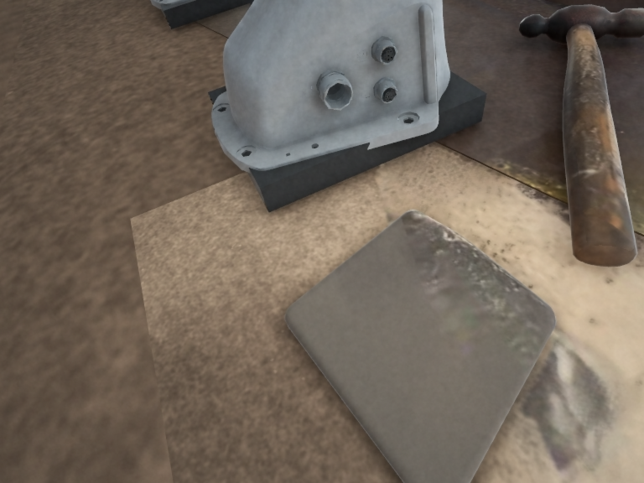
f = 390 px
What's the camera's distance to the grey square slab at (x=475, y=339)? Answer: ~8.2 inches
What is the true 3D distance from the grey square slab at (x=475, y=339) to the hammer at (x=588, y=200)? Answer: ~4.8 inches
Please tell me whether point (x=369, y=431) or point (x=389, y=310) is farther from the camera. Answer: point (x=389, y=310)
What's nearer the camera in this picture, point (x=381, y=259) or point (x=430, y=328)? Answer: point (x=430, y=328)
Tell me the distance from the viewpoint to the hammer at (x=588, y=200). Answer: ~9.6 inches
Is the separation between point (x=495, y=380) and the camera under 4.3 inches? Answer: no
What's the camera's distance to point (x=390, y=394)? Answer: ~7.7 inches
Between point (x=369, y=431) and point (x=373, y=274), what's the distance? Answer: ~3.6 inches
